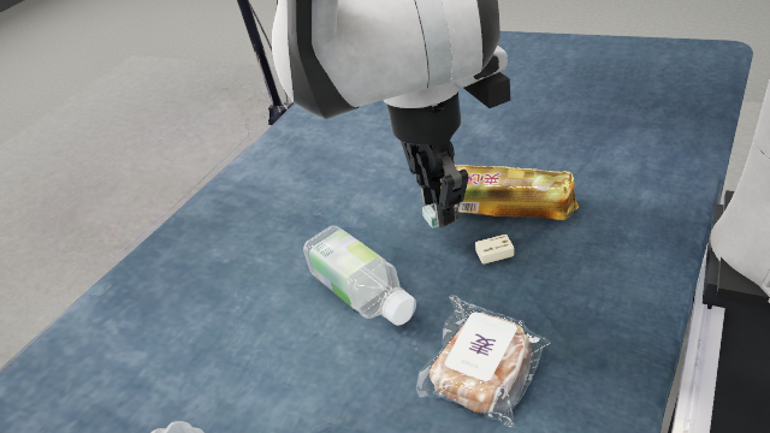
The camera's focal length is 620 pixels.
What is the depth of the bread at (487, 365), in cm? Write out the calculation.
True size ≈ 8.9 cm
Opposite edges: (442, 347), (530, 383)
Size in pixels = √((530 - 442)² + (383 - 347)²) = 95 px
Depth = focal length × true size / size in pixels = 620 × 8.9 / 95 = 58.1 cm
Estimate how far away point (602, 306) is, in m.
0.665
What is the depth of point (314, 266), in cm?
73.3
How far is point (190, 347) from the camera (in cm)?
70.8
